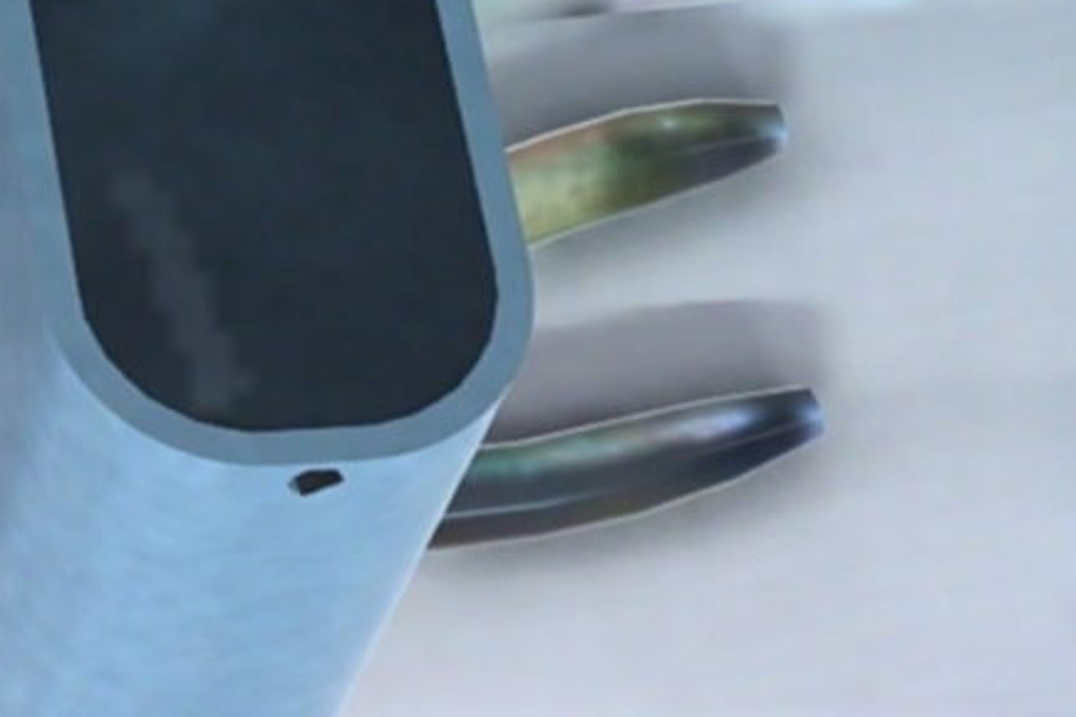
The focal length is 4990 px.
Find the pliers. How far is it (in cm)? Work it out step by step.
Position in the image: (725, 447)
Endpoints: (610, 419), (630, 518)
Size in the image = √((630 − 610)² + (518 − 419)²) = 101 px
True size ≈ 1.5 cm
Depth = focal length × true size / size in the image = 4990 × 1.5 / 101 = 74.1 cm
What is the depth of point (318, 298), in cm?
47.7
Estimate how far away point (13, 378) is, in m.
0.49
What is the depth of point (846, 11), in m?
0.77
